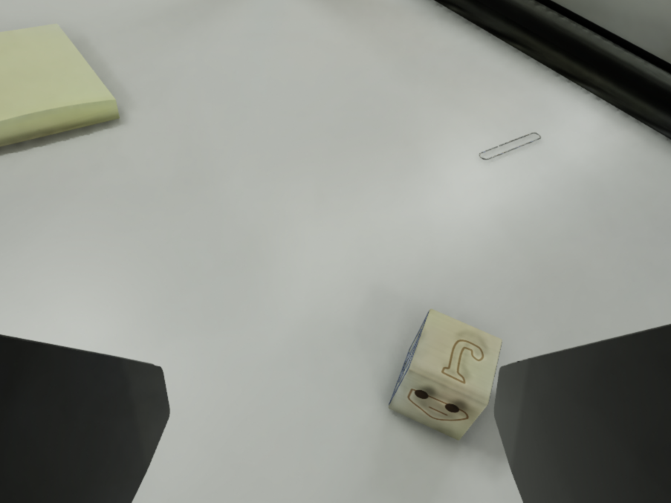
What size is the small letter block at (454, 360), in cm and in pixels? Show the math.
Real size ≈ 4.0 cm
Endpoints: (427, 425), (470, 325)
Apparent size = √((470 − 427)² + (425 − 325)²) = 109 px
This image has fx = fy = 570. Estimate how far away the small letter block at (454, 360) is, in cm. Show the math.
Depth = focal length × real size ÷ apparent size = 570 × 4.0 ÷ 109 = 20.9 cm
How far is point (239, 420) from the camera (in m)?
0.20
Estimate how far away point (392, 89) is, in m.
0.37
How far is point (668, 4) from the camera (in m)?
0.51
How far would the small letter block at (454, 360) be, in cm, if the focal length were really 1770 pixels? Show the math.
Depth = focal length × real size ÷ apparent size = 1770 × 4.0 ÷ 109 = 65.0 cm
